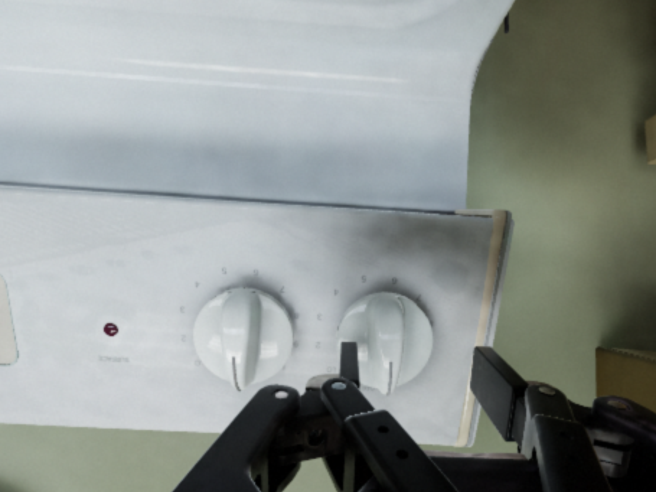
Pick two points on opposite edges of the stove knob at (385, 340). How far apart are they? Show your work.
Physical span ≈ 5.1 cm
Opposite edges: (351, 304), (417, 374)
Apparent span = √((417 - 351)² + (374 - 304)²) = 96 px
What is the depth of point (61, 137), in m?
0.234
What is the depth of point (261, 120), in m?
0.238
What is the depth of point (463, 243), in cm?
17.9
